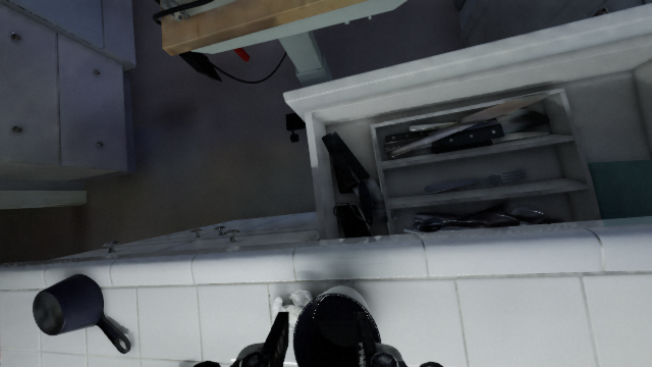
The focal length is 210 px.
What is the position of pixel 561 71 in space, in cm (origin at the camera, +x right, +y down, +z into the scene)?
(37.0, -17.5, 32.2)

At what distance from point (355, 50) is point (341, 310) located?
4.427 ft

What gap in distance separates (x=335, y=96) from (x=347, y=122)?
102 millimetres

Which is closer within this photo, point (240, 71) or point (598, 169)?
point (598, 169)

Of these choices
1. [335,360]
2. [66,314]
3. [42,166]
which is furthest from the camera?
[42,166]

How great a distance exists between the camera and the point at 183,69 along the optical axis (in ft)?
4.82

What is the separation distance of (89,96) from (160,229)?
0.93 m

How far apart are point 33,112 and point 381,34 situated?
1874 millimetres

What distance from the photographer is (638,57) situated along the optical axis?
0.30 m

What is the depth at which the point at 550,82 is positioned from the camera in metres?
0.35

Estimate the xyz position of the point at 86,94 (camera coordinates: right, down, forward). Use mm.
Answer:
(-1463, -544, 1252)

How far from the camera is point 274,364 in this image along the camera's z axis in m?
0.10

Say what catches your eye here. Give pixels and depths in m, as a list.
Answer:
- spoon (494, 221): 0.358 m
- utensil (376, 200): 0.391 m
- cutlery tray (571, 187): 0.316 m
- fork (445, 187): 0.383 m

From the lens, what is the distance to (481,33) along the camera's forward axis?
0.83 meters

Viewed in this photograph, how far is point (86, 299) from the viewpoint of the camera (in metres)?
0.32

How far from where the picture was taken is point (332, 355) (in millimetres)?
232

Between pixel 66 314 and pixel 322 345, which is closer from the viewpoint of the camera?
pixel 322 345

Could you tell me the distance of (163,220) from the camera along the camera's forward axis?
4.782ft
